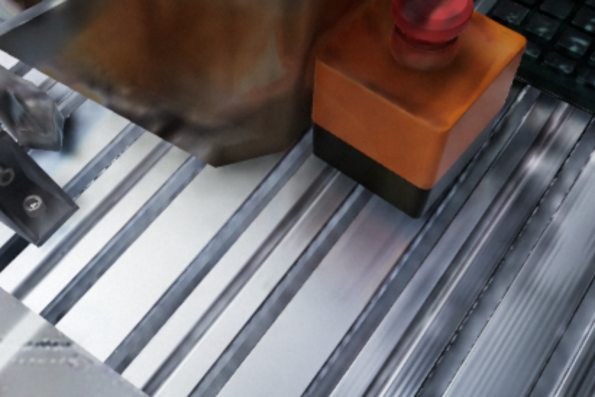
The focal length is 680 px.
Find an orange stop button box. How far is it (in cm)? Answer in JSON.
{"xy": [422, 87], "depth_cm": 28.7}
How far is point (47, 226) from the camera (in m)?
0.329
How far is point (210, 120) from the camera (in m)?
0.297
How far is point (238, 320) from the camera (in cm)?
31.1
